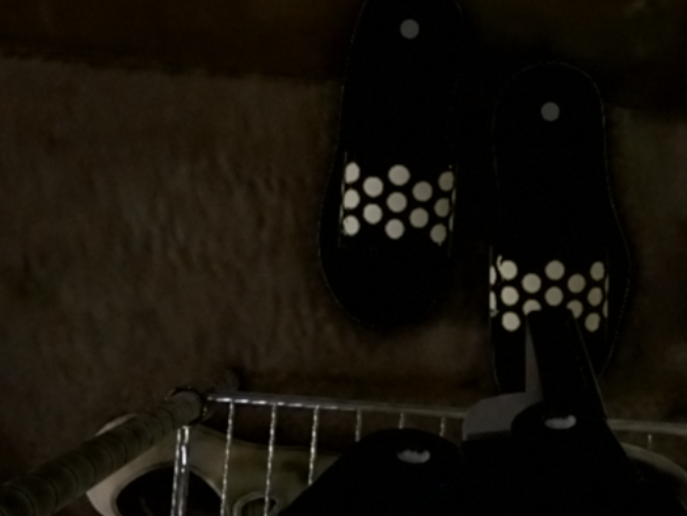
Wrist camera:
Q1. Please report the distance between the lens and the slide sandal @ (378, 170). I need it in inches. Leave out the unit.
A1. 31.7

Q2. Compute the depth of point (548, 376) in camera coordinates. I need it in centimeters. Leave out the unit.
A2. 13.9

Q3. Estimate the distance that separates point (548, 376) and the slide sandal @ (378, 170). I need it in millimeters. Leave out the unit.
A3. 672

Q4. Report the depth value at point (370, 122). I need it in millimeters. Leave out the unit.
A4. 843

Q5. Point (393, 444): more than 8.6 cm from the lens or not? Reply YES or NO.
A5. YES.

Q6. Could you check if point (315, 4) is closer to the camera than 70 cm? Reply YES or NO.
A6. NO.

